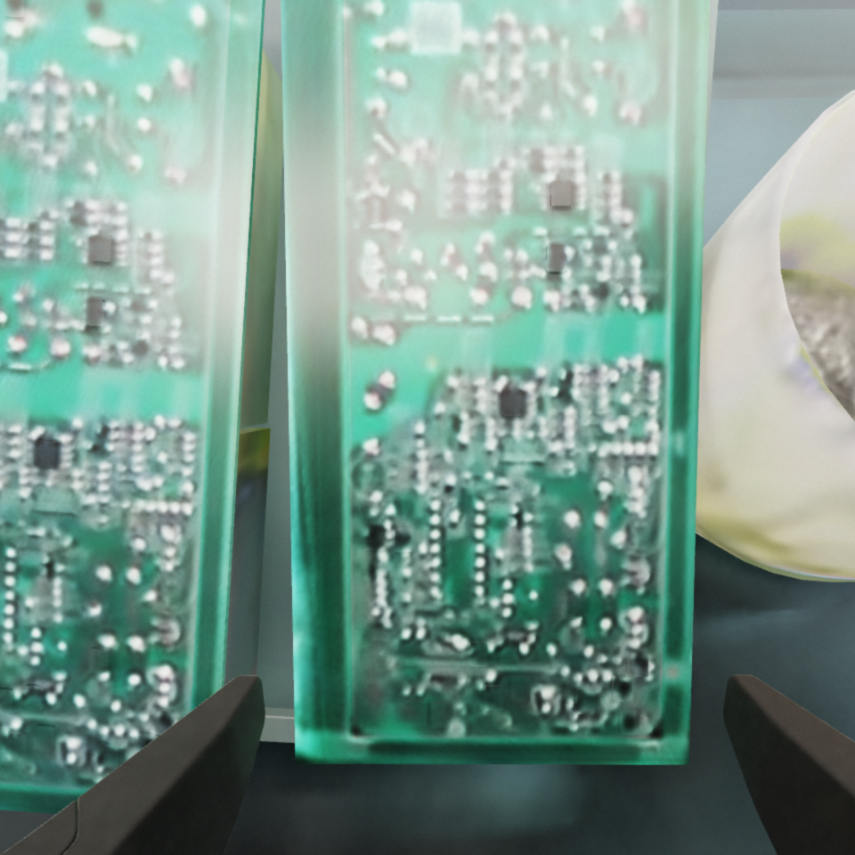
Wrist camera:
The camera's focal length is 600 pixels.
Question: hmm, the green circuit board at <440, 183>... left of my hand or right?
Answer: left

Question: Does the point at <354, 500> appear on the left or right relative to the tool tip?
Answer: left

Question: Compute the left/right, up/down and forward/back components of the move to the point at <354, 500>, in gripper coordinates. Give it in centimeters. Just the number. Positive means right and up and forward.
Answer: (-2.8, 3.2, 2.0)

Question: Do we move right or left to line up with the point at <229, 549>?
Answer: left

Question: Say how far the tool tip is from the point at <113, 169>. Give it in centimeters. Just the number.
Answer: 12.7

